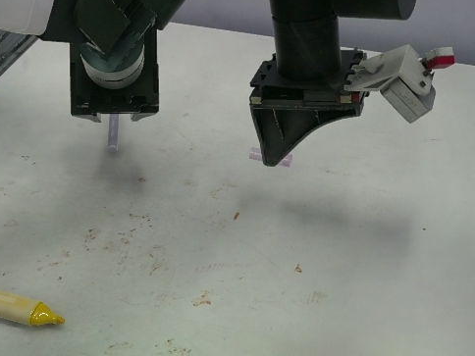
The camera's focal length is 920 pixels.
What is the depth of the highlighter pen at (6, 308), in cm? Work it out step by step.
Physical size ≈ 2.2 cm
Edges: (4, 318), (11, 293)
Apparent size = sqrt((11 - 4)^2 + (318 - 293)^2) = 26 px
Depth = focal length * physical size / apparent size = 920 * 2.2 / 26 = 77.8 cm
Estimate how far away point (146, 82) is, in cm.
88.8
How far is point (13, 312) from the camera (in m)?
0.763
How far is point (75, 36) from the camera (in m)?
0.733
